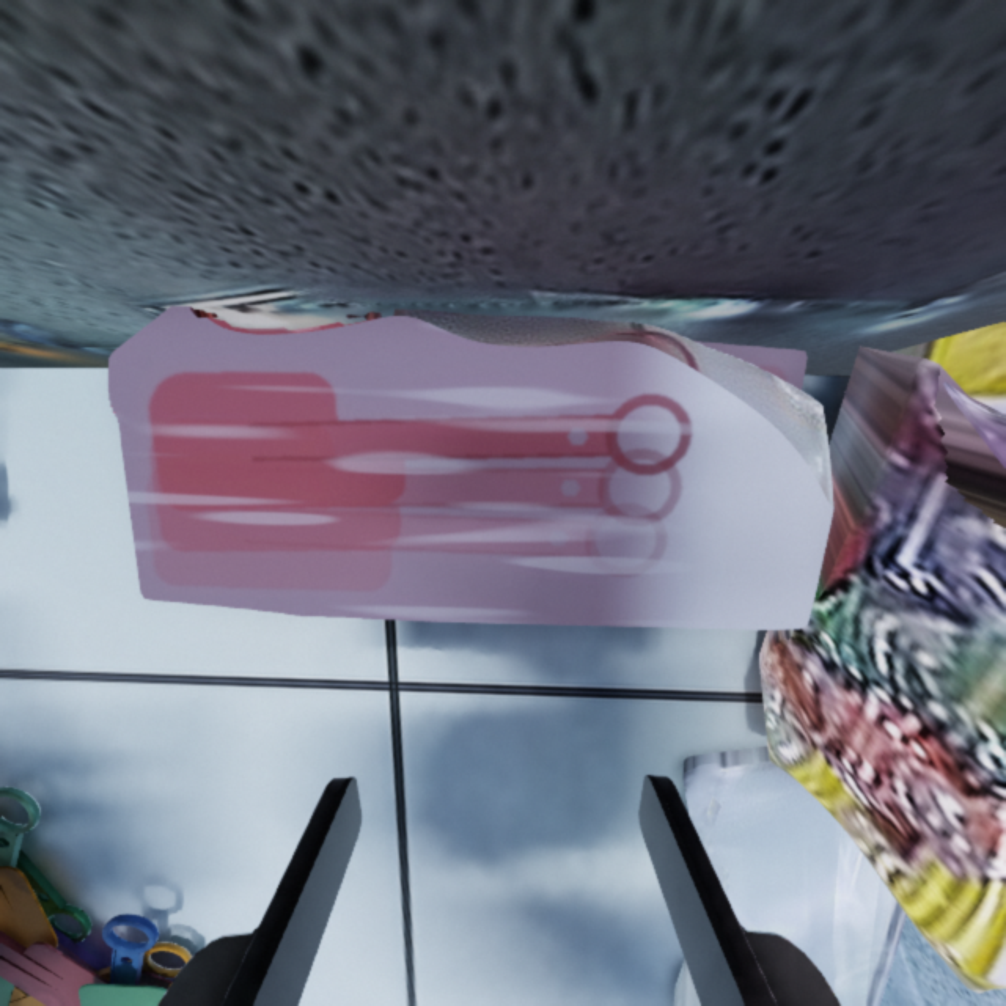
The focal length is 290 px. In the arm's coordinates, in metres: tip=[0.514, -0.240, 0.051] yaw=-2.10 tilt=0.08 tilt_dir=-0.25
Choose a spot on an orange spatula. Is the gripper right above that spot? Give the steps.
Orange spatula: pixel (36, 921)
Spot straight below the gripper: (503, 639)
Gap right in the picture ≈ -0.306 m
Gap up in the picture ≈ -0.198 m
Picture right, in the arm's axes = (cos(yaw), sin(yaw)) = (cos(-2.10), sin(-2.10)) = (-0.505, -0.863)
Picture up, in the arm's axes = (-sin(yaw), cos(yaw)) = (0.863, -0.505)
Move = gap right · picture right + gap up · picture up = -0.306 · (-0.505, -0.863) + (-0.198) · (0.863, -0.505) = (-0.016, 0.364) m
Target = tip + move = (0.514, -0.240) + (-0.016, 0.364) = (0.498, 0.124) m
Length of the move = √((-0.016)² + 0.364²) = 0.364 m
Lined up (within 0.02 m)? 0.364 ≥ 0.02, so no
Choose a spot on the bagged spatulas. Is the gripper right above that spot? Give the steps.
Bagged spatulas: pixel (480, 472)
Spot straight below the gripper: (503, 639)
Gap right in the picture ≈ -0.009 m
Gap up in the picture ≈ 0.097 m
Picture right, in the arm's axes = (cos(yaw), sin(yaw)) = (cos(-2.10), sin(-2.10)) = (-0.505, -0.863)
Picture up, in the arm's axes = (-sin(yaw), cos(yaw)) = (0.863, -0.505)
Move = gap right · picture right + gap up · picture up = -0.009 · (-0.505, -0.863) + 0.097 · (0.863, -0.505) = (0.088, -0.041) m
Target = tip + move = (0.514, -0.240) + (0.088, -0.041) = (0.602, -0.281) m
Length of the move = √(0.088² + (-0.041)²) = 0.097 m
Lined up (within 0.02 m)? 0.097 ≥ 0.02, so no
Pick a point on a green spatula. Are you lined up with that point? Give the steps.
Green spatula: pixel (33, 811)
Spot straight below the gripper: (503, 639)
Gap right in the picture ≈ -0.288 m
Gap up in the picture ≈ -0.113 m
Picture right, in the arm's axes = (cos(yaw), sin(yaw)) = (cos(-2.10), sin(-2.10)) = (-0.505, -0.863)
Picture up, in the arm's axes = (-sin(yaw), cos(yaw)) = (0.863, -0.505)
Move = gap right · picture right + gap up · picture up = -0.288 · (-0.505, -0.863) + (-0.113) · (0.863, -0.505) = (0.048, 0.306) m
Target = tip + move = (0.514, -0.240) + (0.048, 0.306) = (0.562, 0.066) m
Length of the move = √(0.048² + 0.306²) = 0.310 m
Lined up (within 0.02 m)? 0.310 ≥ 0.02, so no
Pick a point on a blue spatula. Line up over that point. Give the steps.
Blue spatula: pixel (134, 953)
Spot straight below the gripper: (503, 639)
Gap right in the picture ≈ -0.239 m
Gap up in the picture ≈ -0.214 m
Picture right, in the arm's axes = (cos(yaw), sin(yaw)) = (cos(-2.10), sin(-2.10)) = (-0.505, -0.863)
Picture up, in the arm's axes = (-sin(yaw), cos(yaw)) = (0.863, -0.505)
Move = gap right · picture right + gap up · picture up = -0.239 · (-0.505, -0.863) + (-0.214) · (0.863, -0.505) = (-0.064, 0.314) m
Target = tip + move = (0.514, -0.240) + (-0.064, 0.314) = (0.450, 0.074) m
Length of the move = √((-0.064)² + 0.314²) = 0.320 m
Already lined up (within 0.02 m)? 0.320 ≥ 0.02, so no
